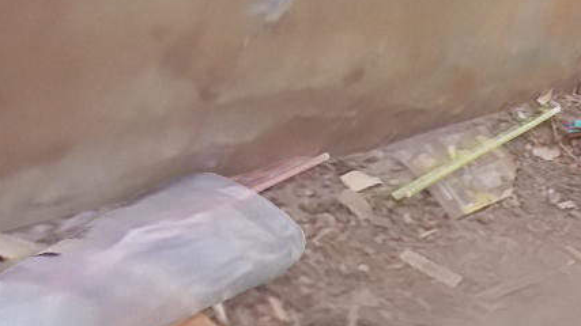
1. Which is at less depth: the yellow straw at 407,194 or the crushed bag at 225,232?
the crushed bag
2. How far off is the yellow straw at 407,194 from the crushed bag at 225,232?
Estimated: 171 millimeters.
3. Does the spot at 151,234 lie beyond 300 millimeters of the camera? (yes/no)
yes
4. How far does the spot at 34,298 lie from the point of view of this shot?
Roughly 449 millimeters from the viewpoint.
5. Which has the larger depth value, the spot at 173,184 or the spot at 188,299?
Farther: the spot at 173,184
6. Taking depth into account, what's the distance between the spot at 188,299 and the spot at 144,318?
roughly 29 millimeters
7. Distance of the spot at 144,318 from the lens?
Maybe 464 millimeters.
